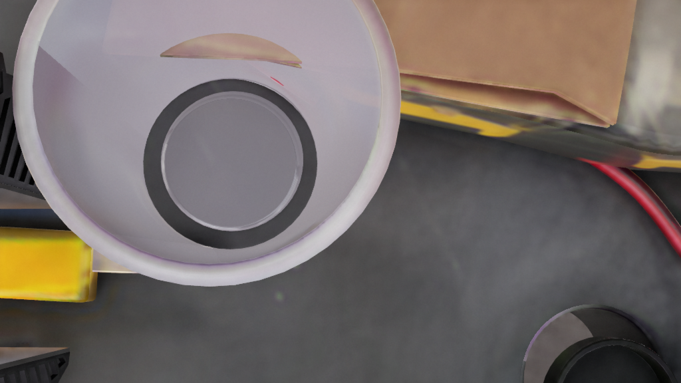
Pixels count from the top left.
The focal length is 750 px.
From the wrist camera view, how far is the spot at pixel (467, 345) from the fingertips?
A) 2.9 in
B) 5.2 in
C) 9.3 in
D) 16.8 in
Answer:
B
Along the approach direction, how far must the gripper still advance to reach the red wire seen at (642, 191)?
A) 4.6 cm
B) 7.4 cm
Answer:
A
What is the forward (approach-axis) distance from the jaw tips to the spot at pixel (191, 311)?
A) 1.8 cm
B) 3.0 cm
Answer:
B
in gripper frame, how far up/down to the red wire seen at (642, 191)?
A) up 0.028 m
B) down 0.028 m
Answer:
A
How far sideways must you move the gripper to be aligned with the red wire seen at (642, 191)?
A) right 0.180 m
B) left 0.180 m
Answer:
A
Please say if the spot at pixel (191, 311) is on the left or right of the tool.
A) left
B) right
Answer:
B
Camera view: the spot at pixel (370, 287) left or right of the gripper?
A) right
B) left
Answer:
A
